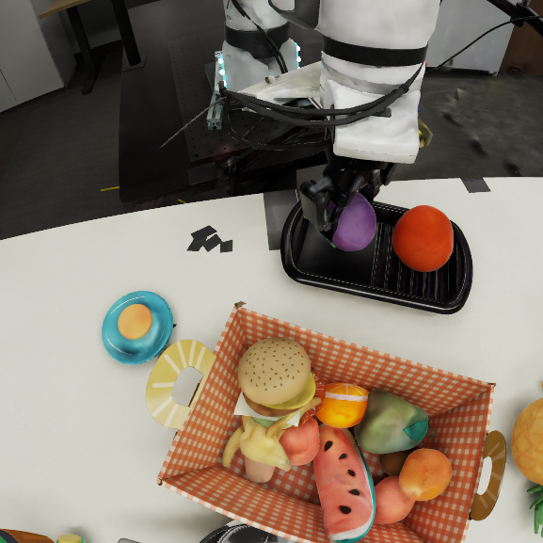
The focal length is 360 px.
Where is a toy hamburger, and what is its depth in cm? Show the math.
Position in the image: (274, 378)
Opposite edges: (238, 370), (310, 370)
Span in pixels = 310 - 238 = 72 px
Actual span: about 6.4 cm
Distance from the camera = focal length * actual span / span in pixels = 360 * 6.4 / 72 = 32.0 cm
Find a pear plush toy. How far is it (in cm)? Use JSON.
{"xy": [391, 412], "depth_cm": 30.2}
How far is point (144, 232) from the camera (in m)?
0.506
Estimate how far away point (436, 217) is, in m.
0.399
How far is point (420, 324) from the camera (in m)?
0.423
